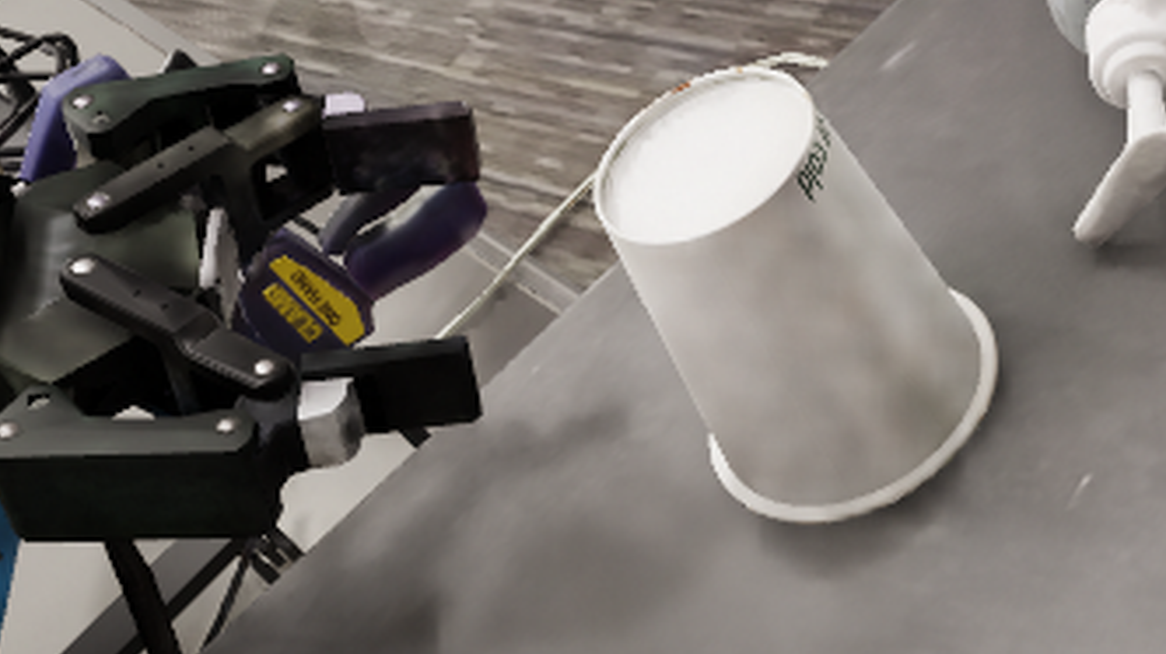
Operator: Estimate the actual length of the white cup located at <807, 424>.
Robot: 11.3 centimeters.
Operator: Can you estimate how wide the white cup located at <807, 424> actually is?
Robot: 6.3 centimeters.
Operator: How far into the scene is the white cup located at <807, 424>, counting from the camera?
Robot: 51.4 centimeters.
